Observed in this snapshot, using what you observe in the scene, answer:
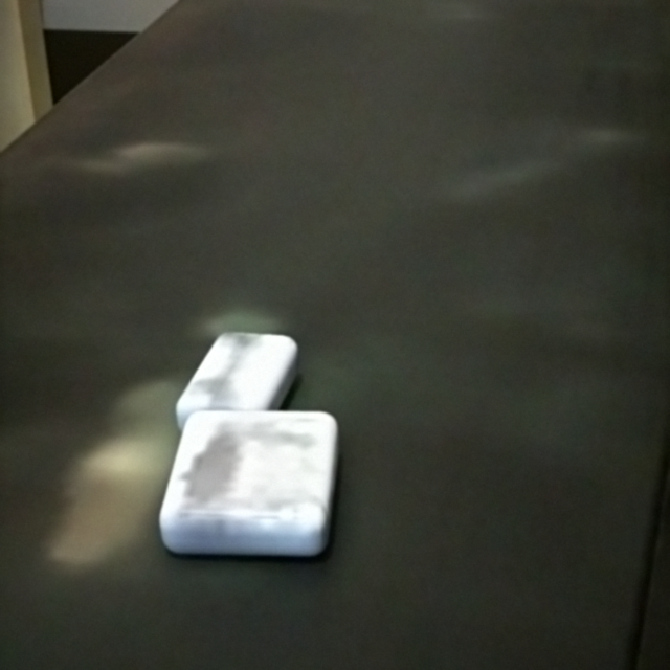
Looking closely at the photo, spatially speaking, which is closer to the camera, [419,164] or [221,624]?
[221,624]

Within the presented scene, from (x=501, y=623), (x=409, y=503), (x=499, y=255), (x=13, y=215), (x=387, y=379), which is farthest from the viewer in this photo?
(x=13, y=215)

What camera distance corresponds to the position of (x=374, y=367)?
14.99 inches

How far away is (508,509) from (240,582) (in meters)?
0.06

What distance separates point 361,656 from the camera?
28.8 centimetres

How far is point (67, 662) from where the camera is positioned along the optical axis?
0.29 meters

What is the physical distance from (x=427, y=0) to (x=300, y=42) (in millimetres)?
71

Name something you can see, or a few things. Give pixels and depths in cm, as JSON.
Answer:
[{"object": "white adapter", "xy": [254, 504], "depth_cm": 31.3}]

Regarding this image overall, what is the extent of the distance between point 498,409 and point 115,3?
4.366 ft

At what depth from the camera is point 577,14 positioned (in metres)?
0.61

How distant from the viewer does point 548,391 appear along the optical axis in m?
0.37

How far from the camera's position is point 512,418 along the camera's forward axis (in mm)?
357

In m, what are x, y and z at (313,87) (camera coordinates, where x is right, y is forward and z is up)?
(-0.008, 0.556, 0.093)

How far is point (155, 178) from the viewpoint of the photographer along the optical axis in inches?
19.35

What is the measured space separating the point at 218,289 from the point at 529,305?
0.290ft

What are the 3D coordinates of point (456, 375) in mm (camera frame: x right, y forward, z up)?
(31, 376, -10)

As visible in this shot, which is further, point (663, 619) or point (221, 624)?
point (663, 619)

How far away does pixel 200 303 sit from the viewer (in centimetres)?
41.5
